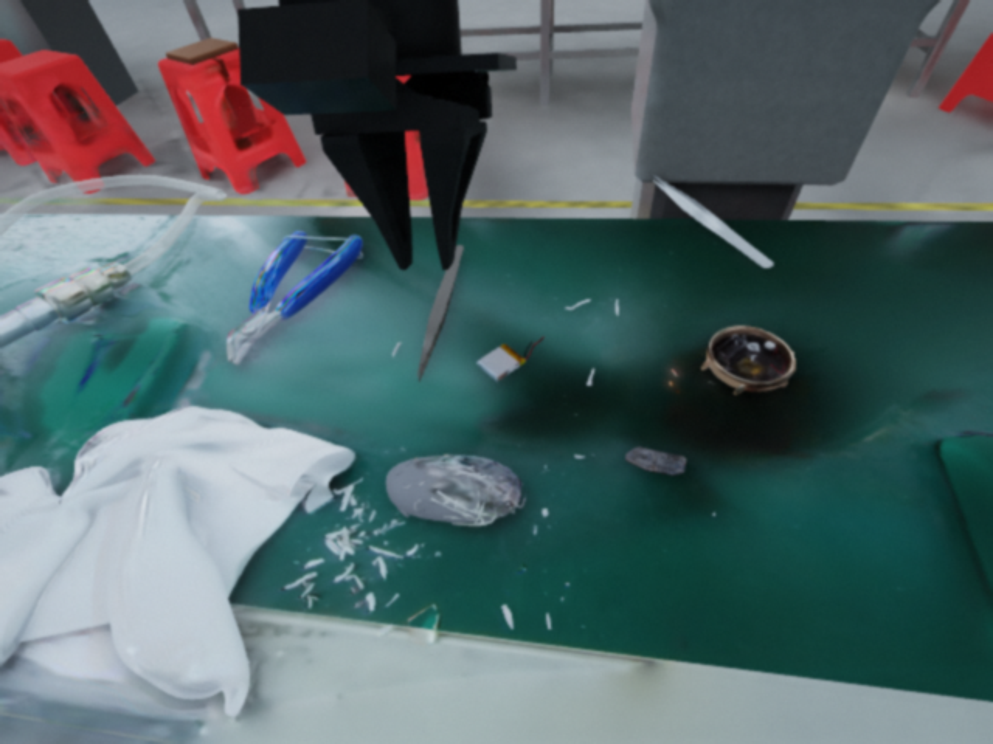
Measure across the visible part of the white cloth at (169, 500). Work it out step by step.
True span ≈ 12.4 cm
Opposite edges: (133, 671), (190, 406)
Span in pixels = √((190 − 133)² + (671 − 406)²) = 271 px
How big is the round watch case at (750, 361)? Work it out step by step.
True span ≈ 4.5 cm
Opposite edges: (715, 334), (784, 387)
Span in pixels = √((784 − 715)² + (387 − 334)²) = 87 px
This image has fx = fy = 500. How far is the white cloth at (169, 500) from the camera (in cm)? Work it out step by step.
Depth = focal length × true span / span in pixels = 500 × 12.4 / 271 = 22.9 cm
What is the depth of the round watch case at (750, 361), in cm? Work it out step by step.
Depth = focal length × true span / span in pixels = 500 × 4.5 / 87 = 25.9 cm
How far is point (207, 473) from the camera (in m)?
0.242
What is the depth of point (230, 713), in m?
0.177
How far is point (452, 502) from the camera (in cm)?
22.0
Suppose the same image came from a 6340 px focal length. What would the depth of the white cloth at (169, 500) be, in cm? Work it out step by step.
Depth = focal length × true span / span in pixels = 6340 × 12.4 / 271 = 290.1 cm
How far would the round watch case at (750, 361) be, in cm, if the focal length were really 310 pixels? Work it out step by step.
Depth = focal length × true span / span in pixels = 310 × 4.5 / 87 = 16.0 cm
